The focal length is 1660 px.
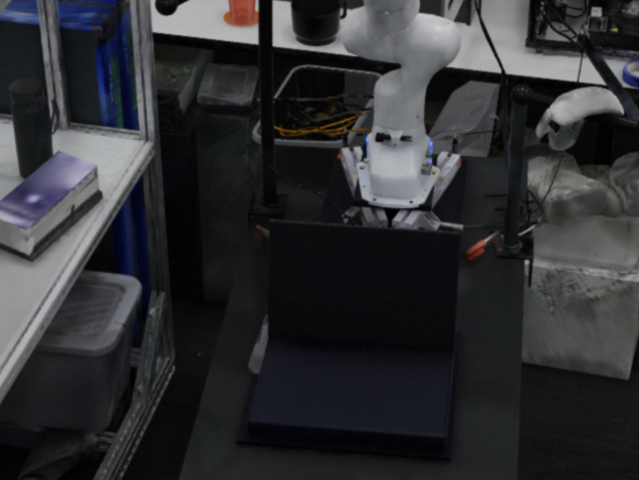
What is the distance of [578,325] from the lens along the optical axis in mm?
4400

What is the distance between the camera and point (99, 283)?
13.730ft

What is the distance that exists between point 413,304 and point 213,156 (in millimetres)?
1410

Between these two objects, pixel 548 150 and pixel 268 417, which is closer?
pixel 268 417

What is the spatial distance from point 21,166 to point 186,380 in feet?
2.861

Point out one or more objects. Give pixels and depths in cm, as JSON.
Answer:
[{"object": "dark open case", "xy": [381, 359], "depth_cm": 317.2}, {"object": "blue box", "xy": [86, 106], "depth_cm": 406.3}, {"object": "blue tape roll", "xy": [634, 66], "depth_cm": 404.3}, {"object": "dark rectangular slab", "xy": [442, 456], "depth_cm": 300.0}, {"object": "book", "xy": [22, 238], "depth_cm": 357.0}, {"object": "cables", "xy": [321, 121], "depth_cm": 444.8}]

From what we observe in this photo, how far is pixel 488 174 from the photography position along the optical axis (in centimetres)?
380.6

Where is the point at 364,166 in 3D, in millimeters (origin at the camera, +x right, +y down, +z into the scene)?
(100, -163, 3702)

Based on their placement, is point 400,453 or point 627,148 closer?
point 400,453

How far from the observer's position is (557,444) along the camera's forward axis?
13.918 feet

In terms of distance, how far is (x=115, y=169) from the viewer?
391.7 centimetres

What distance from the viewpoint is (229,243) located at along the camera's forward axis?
4603 millimetres

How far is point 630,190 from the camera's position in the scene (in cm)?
415.4

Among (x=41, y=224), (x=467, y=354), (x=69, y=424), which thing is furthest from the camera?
(x=69, y=424)

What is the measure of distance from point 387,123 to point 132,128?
3.080 feet

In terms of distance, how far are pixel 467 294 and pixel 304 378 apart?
471 mm

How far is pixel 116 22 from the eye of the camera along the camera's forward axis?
4066mm

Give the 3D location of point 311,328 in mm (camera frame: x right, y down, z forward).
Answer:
(-15, 171, 3211)
